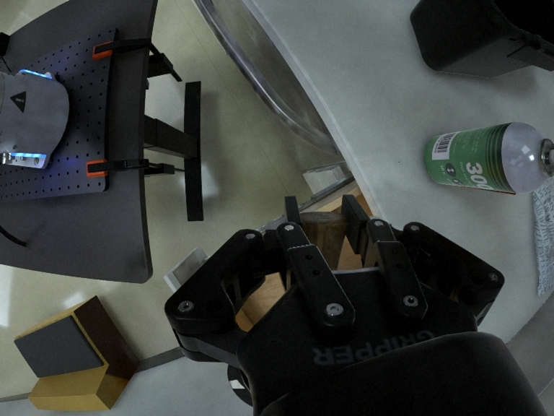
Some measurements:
### Q: distance between the spot at [471, 309] and the spot at [248, 195]? Measure in centimeters. Round it.
The distance is about 111 centimetres.

### Q: distance between the spot at [383, 18] and the spot at [244, 341]? Measure in centimeters. Round it.
The distance is about 40 centimetres.

### Q: distance between the spot at [91, 133] and the spot at [106, 128]? Measure in centimeters. Round it.
The distance is about 3 centimetres.

### which is deeper the spot at [383, 18] or the spot at [471, 309]
The more distant is the spot at [383, 18].

### How far is the spot at [91, 133] from me, looking through this camera? Measure in centimeters. Round it.
The depth is 34 centimetres.

### What depth does the camera see the spot at [483, 167] at? Measure in centimeters. Round it.
About 19 centimetres from the camera.

### Which lies at a shorter distance from the camera: the spot at [244, 341] or the spot at [106, 128]?
The nearer one is the spot at [244, 341].

### Could you estimate how far the spot at [248, 195] is from the camera? Measure in centimeters. Round it.
Roughly 116 centimetres from the viewpoint.

